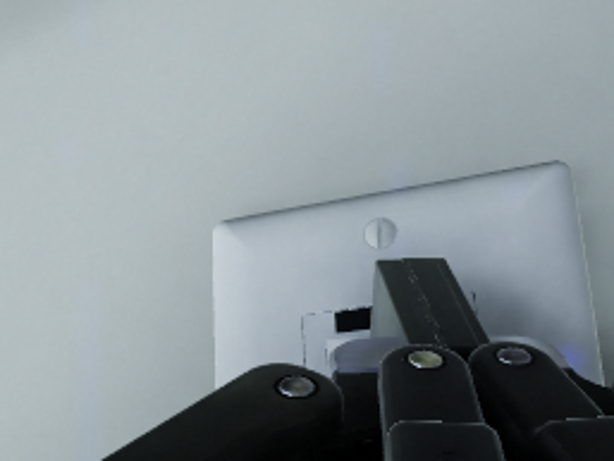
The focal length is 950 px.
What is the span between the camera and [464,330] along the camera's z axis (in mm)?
142

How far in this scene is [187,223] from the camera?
214mm

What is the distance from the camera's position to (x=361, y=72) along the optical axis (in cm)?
21.5

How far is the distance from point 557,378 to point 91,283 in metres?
0.12

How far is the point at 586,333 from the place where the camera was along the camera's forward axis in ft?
0.58

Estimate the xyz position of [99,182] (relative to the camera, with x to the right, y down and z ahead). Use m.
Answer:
(-0.049, -0.011, 0.225)

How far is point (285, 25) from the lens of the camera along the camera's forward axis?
8.91 inches

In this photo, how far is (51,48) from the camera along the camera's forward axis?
245 millimetres

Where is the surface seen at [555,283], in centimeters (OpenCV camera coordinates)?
(4.6, 1.0, 18.0)

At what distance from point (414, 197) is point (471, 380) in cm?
7.6

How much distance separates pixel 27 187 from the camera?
23.1 centimetres

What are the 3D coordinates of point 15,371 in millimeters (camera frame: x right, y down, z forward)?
(-67, 32, 213)

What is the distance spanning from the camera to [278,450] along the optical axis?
113mm

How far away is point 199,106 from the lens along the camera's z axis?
225 millimetres

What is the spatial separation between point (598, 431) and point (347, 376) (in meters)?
0.04
